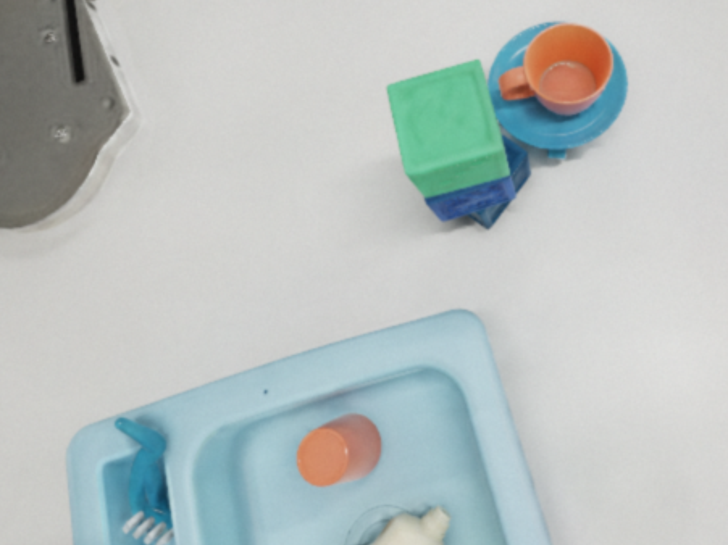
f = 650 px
Question: From the camera's point of view, is the blue dish brush near (155,503) more than 0.93 m away?
Answer: nope

Question: What's the difference between how far the grey metal plate near (28,160) is and how far the orange cup near (572,66) is from the camera in m? A rough figure will do.
Answer: Around 0.15 m deeper.

Question: what is distance between the blue dish brush near (155,503) and the grey metal plate near (28,160)
Measure in m. A rough figure will do.
Answer: approx 0.32 m

